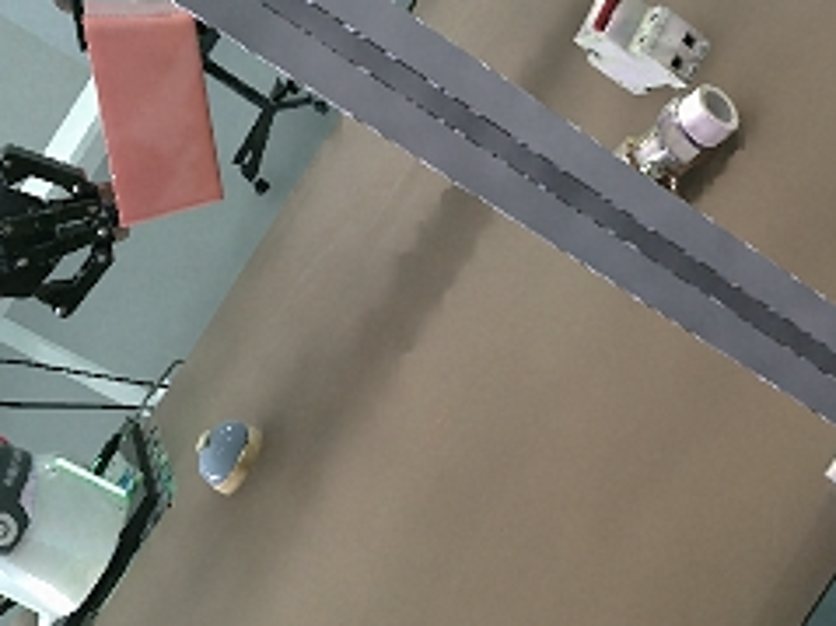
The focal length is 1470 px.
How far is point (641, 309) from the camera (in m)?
0.874
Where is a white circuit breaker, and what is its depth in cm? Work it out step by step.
Position in the image: (624, 47)
Edges: (591, 11), (692, 78)
Span in pixels = √((692 - 591)² + (78 - 11)²) = 121 px
Real span ≈ 8.4 cm
Depth = focal length × real span / span in pixels = 1470 × 8.4 / 121 = 102.0 cm
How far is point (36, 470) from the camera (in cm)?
146.1
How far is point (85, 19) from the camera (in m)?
0.955
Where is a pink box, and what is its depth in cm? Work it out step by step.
Position in the image: (166, 145)
Edges: (135, 0), (174, 212)
Span in pixels = √((174 - 135)² + (212 - 0)²) = 216 px
Real span ≈ 14.8 cm
Depth = focal length × real span / span in pixels = 1470 × 14.8 / 216 = 100.7 cm
